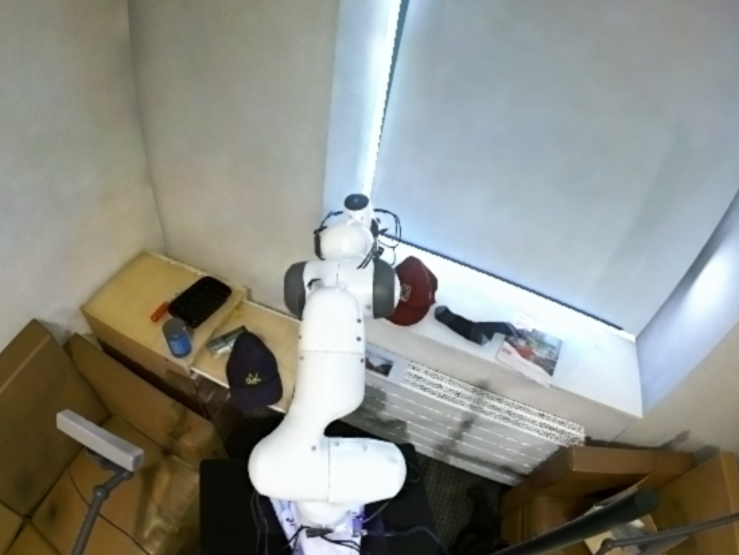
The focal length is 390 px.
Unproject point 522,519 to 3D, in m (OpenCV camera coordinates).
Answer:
(0.616, 0.943, 1.268)

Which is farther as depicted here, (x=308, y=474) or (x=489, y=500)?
(x=489, y=500)

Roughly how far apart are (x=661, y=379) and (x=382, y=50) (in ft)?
4.864

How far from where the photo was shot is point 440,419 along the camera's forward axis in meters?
1.388

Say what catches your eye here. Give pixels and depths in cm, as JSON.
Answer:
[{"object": "dark sock", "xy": [477, 330], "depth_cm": 132.1}, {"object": "dark blue cap", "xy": [257, 388], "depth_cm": 113.2}, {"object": "magazine", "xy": [545, 346], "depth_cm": 133.1}, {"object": "black plastic tray", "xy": [193, 299], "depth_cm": 133.2}, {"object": "blue can", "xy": [179, 346], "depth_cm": 111.3}]

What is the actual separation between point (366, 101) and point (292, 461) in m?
1.055

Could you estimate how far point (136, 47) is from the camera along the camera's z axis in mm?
1008

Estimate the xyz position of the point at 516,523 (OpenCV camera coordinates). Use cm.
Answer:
(60.7, 98.8, 130.6)

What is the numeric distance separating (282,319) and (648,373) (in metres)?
1.417

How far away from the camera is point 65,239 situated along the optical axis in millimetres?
1062

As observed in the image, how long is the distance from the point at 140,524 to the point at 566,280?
174.9cm

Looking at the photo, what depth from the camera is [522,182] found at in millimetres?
1244

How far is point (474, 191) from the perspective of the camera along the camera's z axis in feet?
4.399

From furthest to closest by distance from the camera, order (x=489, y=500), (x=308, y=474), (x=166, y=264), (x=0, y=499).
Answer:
(x=489, y=500)
(x=166, y=264)
(x=0, y=499)
(x=308, y=474)

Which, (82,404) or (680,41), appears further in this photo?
(82,404)

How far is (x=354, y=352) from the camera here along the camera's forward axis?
590 mm

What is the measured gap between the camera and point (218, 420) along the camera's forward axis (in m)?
1.446

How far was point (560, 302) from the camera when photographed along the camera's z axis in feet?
4.777
